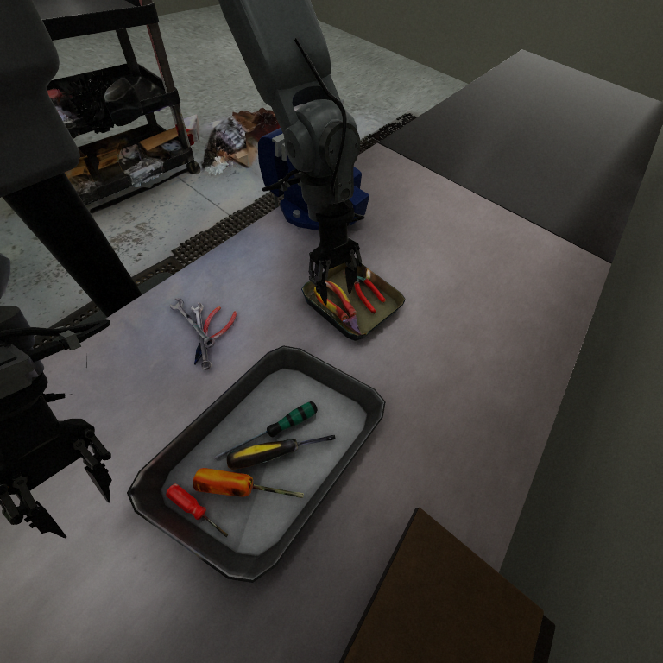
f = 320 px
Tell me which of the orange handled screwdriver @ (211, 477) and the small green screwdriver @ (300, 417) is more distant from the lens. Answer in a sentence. In this photo, of the orange handled screwdriver @ (211, 477) and the small green screwdriver @ (300, 417), the more distant one is the small green screwdriver.
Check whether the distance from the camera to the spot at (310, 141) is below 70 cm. Yep.
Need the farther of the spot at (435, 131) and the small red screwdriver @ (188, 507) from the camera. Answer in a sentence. For the spot at (435, 131) versus the small red screwdriver @ (188, 507), the deeper object is the spot at (435, 131).
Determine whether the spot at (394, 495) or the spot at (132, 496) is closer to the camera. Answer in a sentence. The nearer to the camera, of the spot at (394, 495) and the spot at (132, 496), is the spot at (132, 496).
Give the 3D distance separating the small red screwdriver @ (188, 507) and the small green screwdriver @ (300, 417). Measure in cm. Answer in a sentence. Measured point to point, the small red screwdriver @ (188, 507) and the small green screwdriver @ (300, 417) are 21.5 cm apart.
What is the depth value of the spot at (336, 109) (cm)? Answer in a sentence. From the viewpoint of this photo, the spot at (336, 109) is 41.8 cm away.
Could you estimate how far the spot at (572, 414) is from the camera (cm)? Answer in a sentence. The spot at (572, 414) lies at roughly 91.0 cm from the camera.
